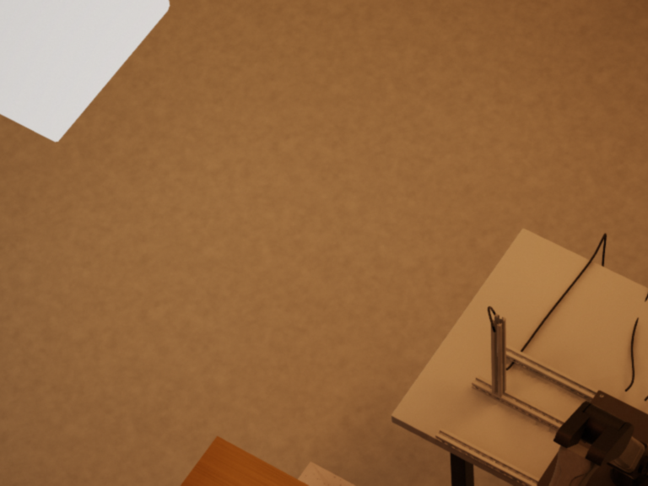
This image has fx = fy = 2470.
The distance from the camera to the surface at [499, 163] is 566 cm.
Of the surface at [210, 105] and the surface at [544, 337], the camera is closer to the surface at [544, 337].
A string stretched from the surface at [526, 47] to the surface at [280, 67] would measure 58 cm.
The range from the camera to the surface at [280, 67] is 586 cm.
